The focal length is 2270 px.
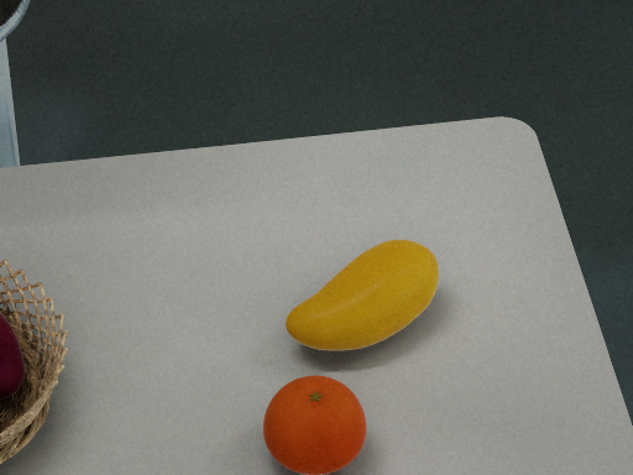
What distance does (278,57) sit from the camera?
3.198m

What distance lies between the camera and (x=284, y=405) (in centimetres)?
166.5

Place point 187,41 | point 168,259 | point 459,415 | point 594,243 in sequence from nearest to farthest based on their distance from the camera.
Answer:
point 459,415 < point 168,259 < point 594,243 < point 187,41

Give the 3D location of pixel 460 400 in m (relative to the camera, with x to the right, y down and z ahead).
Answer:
(0.111, 0.125, 1.743)

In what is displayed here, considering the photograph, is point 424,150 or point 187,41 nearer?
point 424,150

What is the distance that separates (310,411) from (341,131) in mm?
1456

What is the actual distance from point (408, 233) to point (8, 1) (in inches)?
18.64

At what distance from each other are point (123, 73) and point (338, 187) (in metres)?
1.306

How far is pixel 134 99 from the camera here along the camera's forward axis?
3133 mm

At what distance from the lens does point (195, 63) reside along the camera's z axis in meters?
3.188

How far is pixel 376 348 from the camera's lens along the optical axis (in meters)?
1.782

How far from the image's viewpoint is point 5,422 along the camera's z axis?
1701 mm

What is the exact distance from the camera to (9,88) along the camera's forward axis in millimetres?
2200

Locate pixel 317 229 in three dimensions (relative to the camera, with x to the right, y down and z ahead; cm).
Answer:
(0.1, -0.7, 187.7)

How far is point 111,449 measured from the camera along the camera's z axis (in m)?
1.708

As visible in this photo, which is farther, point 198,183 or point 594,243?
point 594,243

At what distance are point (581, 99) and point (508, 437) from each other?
1474mm
